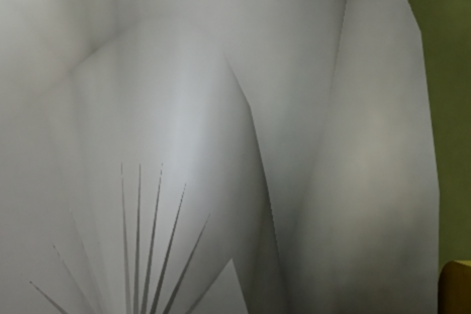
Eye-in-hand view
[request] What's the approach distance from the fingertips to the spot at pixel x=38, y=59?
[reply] 0.9 cm
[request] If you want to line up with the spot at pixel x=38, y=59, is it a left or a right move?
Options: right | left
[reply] left
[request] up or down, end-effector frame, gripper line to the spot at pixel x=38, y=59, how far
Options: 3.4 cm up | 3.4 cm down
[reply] 3.4 cm up
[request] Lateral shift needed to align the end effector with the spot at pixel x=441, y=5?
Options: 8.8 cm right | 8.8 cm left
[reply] 8.8 cm right
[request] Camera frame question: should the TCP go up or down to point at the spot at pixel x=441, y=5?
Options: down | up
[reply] up
